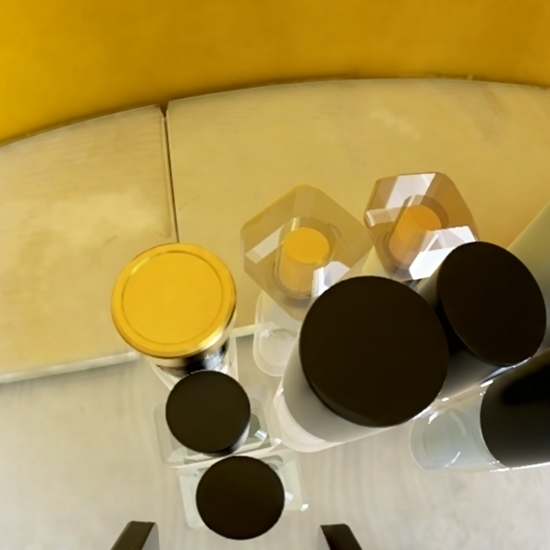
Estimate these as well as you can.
**Question:** Depth reading at the rectangular block near column 75, row 205? (in millimeters)
**Answer:** 187 mm

**Question:** Depth reading at the spot at pixel column 131, row 289? (in millimeters)
**Answer:** 83 mm

**Question:** Depth reading at the spot at pixel column 104, row 177? (in millimeters)
**Answer:** 197 mm

**Question:** Depth reading at the spot at pixel column 214, row 546? (in millimeters)
**Answer:** 128 mm

